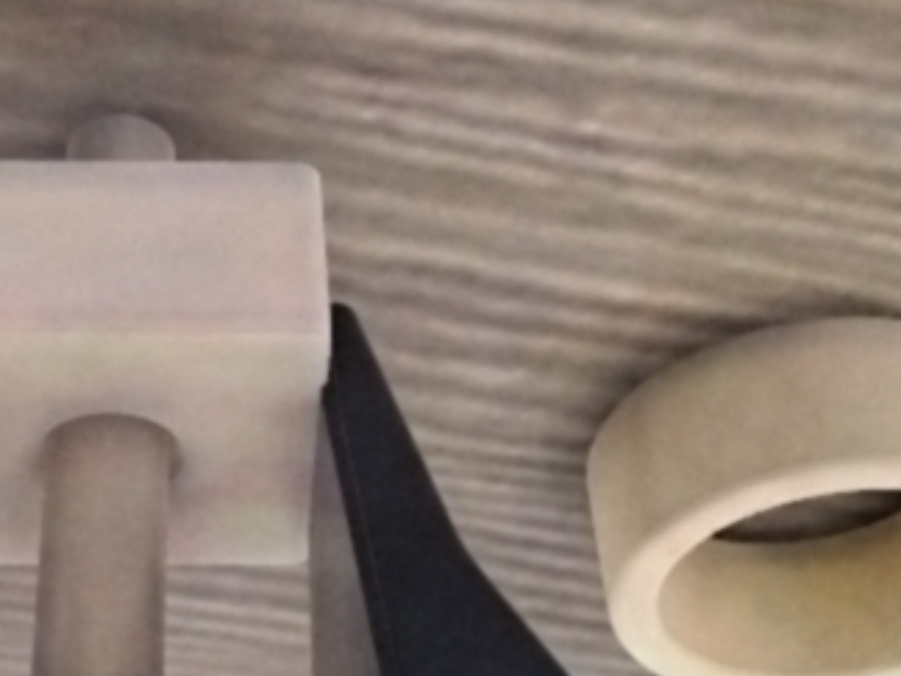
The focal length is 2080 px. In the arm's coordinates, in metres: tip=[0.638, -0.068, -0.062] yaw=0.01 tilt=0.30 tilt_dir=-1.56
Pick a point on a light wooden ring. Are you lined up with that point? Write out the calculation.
Light wooden ring: at (666, 491)
Where the gripper would land: (132, 161)
Offset right in the image ≈ 0.047 m
Offset up in the image ≈ -0.028 m
Image right, in the arm's axes = (cos(yaw), sin(yaw)) = (cos(0.01), sin(0.01)) = (1.000, 0.010)
Image up, in the arm's axes = (-sin(yaw), cos(yaw)) = (-0.010, 1.000)
Move = offset right · image right + offset up · image up = 0.047 · (1.000, 0.010) + (-0.028) · (-0.010, 1.000) = (0.047, -0.028) m
Target = tip + move = (0.638, -0.068) + (0.047, -0.028) = (0.685, -0.096) m
Distance to move = √(0.047² + (-0.028)²) = 0.055 m
Lined up (within 0.02 m)? 0.055 ≥ 0.02, so no
